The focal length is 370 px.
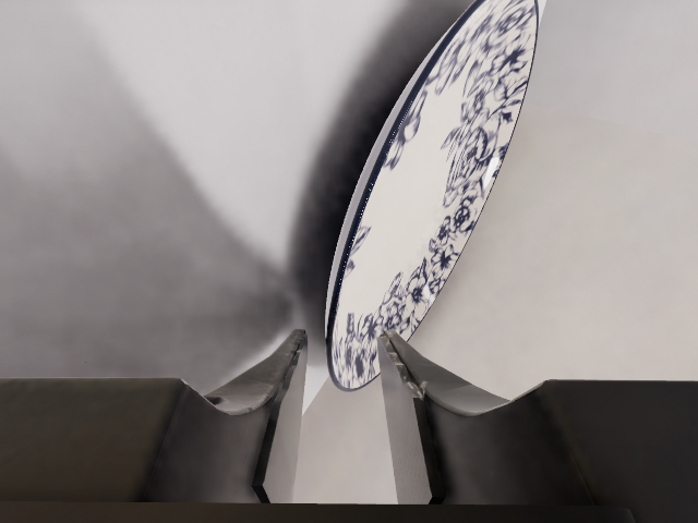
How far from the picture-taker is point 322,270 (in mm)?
163

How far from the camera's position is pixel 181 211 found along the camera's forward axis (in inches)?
3.40

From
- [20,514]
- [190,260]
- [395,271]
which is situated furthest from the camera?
[395,271]

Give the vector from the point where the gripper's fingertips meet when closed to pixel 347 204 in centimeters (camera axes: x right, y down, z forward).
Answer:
(0.1, -4.7, 1.1)

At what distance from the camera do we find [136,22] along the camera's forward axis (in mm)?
62

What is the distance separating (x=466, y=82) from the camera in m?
0.19

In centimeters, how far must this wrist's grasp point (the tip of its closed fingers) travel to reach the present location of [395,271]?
9.7

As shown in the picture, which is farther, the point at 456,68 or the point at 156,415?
the point at 456,68

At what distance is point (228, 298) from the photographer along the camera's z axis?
0.378 ft

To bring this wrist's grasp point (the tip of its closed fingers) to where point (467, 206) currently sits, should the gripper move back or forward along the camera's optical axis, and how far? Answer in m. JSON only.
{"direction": "forward", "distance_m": 0.151}

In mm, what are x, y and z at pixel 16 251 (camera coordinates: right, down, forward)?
(-56, -2, 61)

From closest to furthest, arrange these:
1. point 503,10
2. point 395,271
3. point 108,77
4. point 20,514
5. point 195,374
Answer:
point 20,514, point 108,77, point 195,374, point 503,10, point 395,271

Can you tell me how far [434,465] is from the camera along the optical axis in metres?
0.07

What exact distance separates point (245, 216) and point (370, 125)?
0.07 meters

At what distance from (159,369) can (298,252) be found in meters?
0.06

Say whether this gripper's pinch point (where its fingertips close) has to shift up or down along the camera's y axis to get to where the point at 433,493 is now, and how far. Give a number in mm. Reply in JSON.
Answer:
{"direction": "down", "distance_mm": 20}

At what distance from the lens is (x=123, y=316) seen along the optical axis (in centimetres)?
8.5

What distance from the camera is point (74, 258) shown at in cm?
7.0

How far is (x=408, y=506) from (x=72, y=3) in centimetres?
7.7

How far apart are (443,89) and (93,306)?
161 mm

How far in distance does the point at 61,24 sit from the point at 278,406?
0.08m

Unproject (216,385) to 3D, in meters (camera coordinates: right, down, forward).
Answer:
(-0.047, 0.044, 0.131)

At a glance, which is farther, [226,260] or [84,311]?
[226,260]

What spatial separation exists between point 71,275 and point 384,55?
116 mm

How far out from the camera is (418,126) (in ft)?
0.54

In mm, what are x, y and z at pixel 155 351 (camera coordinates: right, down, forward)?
(-52, 24, 99)
